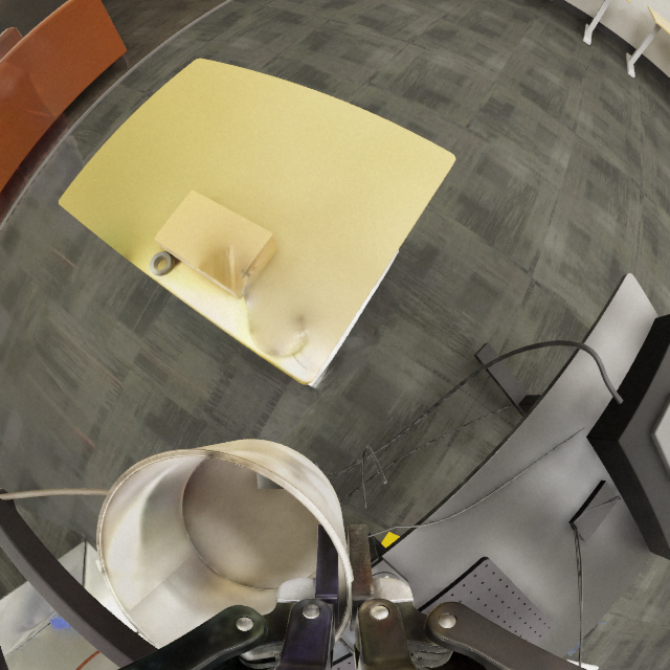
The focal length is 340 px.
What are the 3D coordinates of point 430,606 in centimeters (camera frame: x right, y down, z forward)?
(16.2, 45.9, 43.5)

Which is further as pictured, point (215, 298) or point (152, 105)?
point (152, 105)

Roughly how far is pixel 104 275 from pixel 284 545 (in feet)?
5.315

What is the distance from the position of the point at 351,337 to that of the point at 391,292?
238 mm

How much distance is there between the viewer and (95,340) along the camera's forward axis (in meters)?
1.275

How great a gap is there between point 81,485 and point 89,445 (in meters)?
0.211

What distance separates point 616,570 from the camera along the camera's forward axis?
44.6 centimetres

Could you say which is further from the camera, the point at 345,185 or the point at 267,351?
the point at 345,185

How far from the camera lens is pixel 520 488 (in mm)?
483

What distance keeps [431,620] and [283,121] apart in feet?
2.900

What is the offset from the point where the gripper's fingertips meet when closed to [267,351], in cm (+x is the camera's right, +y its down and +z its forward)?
(-12.5, -5.1, 49.3)

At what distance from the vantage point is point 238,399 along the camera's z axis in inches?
48.80

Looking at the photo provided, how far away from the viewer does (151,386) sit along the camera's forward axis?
124.3 centimetres

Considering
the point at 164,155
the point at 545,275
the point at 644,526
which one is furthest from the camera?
the point at 545,275

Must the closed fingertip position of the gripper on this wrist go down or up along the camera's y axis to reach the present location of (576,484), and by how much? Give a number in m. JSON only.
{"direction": "down", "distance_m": 0.196}

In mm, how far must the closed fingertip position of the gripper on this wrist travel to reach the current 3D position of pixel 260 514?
61

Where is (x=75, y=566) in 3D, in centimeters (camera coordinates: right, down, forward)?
(-115.7, 103.5, 96.4)

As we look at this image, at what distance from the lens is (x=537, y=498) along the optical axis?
48.0cm

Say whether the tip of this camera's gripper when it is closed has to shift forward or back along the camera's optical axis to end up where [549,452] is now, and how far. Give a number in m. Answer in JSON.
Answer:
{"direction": "forward", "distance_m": 0.371}

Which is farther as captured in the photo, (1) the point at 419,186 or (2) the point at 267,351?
(1) the point at 419,186

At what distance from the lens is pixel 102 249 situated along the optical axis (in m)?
1.353

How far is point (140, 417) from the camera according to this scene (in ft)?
4.003

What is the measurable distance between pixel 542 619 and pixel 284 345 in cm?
76.7

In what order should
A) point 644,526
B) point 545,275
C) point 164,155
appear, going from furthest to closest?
1. point 545,275
2. point 164,155
3. point 644,526

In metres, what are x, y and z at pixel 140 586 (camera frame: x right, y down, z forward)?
(-0.080, 0.104, 0.098)

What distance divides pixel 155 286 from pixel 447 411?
1300 millimetres

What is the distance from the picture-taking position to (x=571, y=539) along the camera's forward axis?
46.4 cm
